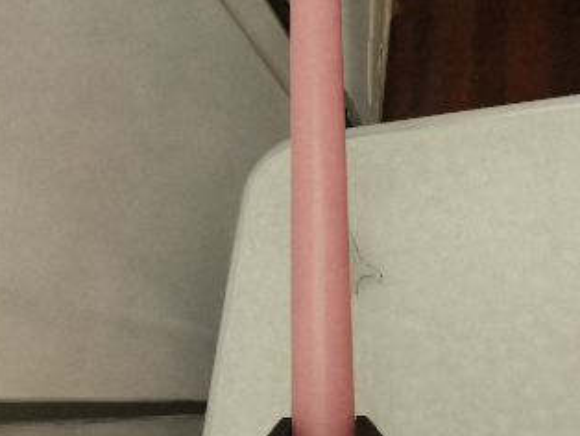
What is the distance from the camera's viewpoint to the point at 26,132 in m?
0.317

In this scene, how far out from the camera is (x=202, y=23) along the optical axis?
20.43 inches

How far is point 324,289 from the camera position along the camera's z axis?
10.6cm

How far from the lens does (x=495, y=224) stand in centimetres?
25.3

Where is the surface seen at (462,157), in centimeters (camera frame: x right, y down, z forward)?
(11.9, -3.7, 28.2)

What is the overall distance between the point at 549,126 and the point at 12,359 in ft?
1.217

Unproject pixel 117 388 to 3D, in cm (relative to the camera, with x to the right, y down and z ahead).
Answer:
(-13.6, 14.0, 32.9)

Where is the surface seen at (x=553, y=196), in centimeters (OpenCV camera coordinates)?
(16.2, -1.1, 24.4)

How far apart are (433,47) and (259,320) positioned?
3.617ft

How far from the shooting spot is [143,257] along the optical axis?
383 mm

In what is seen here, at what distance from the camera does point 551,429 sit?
0.635ft

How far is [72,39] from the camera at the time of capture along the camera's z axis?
0.365 meters

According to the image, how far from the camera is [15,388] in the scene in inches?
10.54

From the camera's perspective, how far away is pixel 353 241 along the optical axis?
293 millimetres
